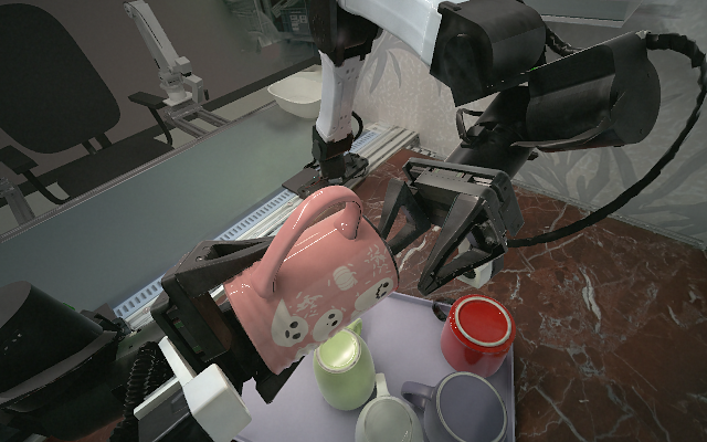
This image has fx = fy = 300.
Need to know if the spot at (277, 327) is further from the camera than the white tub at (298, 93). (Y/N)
N
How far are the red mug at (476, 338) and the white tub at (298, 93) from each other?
approximately 1072 mm
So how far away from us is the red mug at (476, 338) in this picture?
approximately 385 mm
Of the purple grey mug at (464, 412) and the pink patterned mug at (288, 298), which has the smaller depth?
the pink patterned mug
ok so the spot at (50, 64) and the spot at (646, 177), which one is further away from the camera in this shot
the spot at (50, 64)
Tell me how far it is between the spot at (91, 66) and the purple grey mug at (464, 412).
approximately 2057 mm
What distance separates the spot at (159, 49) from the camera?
approximately 943 mm
